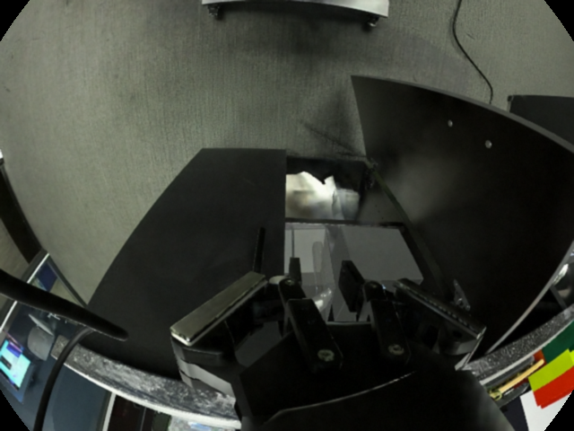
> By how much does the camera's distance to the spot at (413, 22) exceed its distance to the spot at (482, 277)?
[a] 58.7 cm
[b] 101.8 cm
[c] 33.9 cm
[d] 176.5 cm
[c]
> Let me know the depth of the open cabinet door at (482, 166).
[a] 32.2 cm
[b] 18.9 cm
[b]
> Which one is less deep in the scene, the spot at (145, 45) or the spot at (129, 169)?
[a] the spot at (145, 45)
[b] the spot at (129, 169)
[a]
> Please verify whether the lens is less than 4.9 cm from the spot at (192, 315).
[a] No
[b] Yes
[a]
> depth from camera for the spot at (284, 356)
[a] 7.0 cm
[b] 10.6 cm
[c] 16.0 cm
[a]
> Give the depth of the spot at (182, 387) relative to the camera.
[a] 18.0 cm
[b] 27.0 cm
[a]
